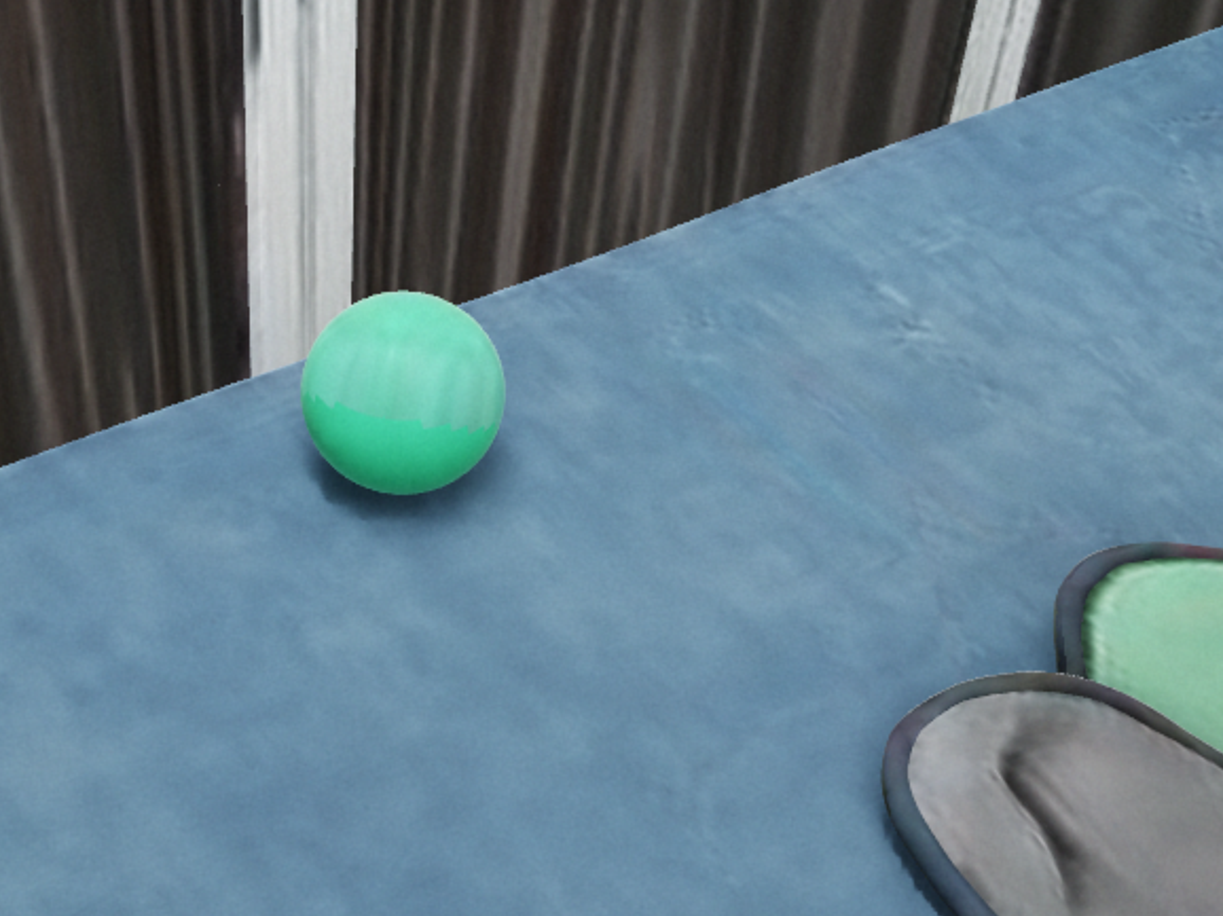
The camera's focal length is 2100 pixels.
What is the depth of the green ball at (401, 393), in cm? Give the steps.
Real size ≈ 6.2 cm
Edge pixels: (331, 465), (474, 321)
Size in the image = √((474 - 331)² + (465 - 321)²) = 203 px
Distance = focal length × real size / size in the image = 2100 × 6.2 / 203 = 64.1 cm
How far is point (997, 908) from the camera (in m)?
0.549
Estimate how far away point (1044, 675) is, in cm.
60.2
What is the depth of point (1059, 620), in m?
0.627
